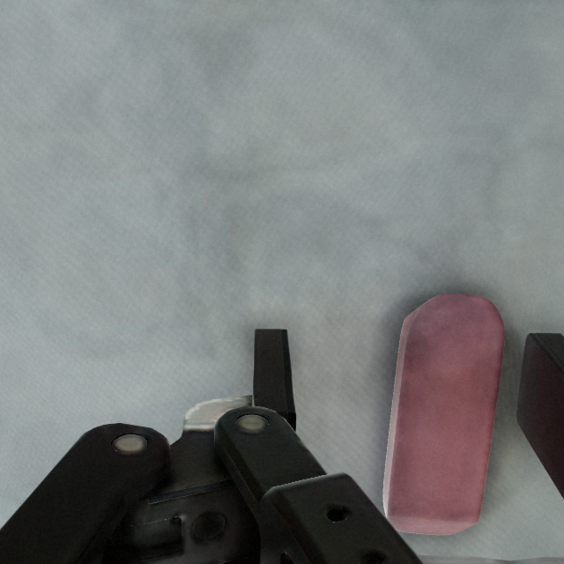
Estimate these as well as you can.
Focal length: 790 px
In the plane perpendicular to the gripper's axis, the tool must move to align with pixel (125, 38) by 0.057 meters to the left and 0.067 meters up.
Compared with the jaws, pixel (4, 256) is off to the left.
The gripper's remaining advance to be level with pixel (125, 38) is 0.007 meters.
To bring the jaws onto pixel (4, 256) vertically in the wrist view, the gripper should travel 0.021 meters up.
